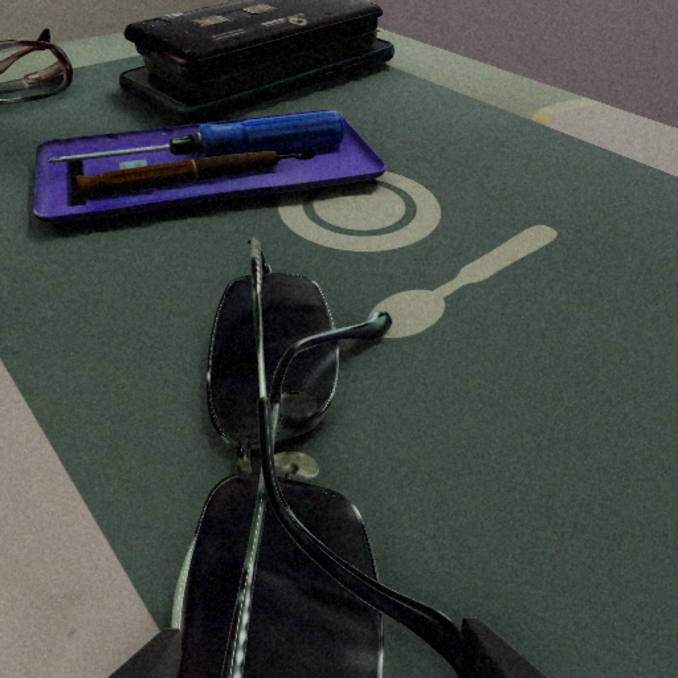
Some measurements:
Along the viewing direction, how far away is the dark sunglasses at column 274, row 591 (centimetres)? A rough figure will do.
The dark sunglasses at column 274, row 591 sits about 11 cm away.

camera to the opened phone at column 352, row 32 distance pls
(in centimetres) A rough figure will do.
Approximately 34 cm.

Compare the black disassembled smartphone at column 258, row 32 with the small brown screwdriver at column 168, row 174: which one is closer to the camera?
The nearer one is the small brown screwdriver.

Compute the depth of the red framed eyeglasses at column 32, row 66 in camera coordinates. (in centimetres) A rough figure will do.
Somewhere near 31 cm.

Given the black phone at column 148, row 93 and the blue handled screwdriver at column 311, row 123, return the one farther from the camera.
That's the black phone.

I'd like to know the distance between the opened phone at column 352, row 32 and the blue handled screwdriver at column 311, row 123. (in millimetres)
114 mm

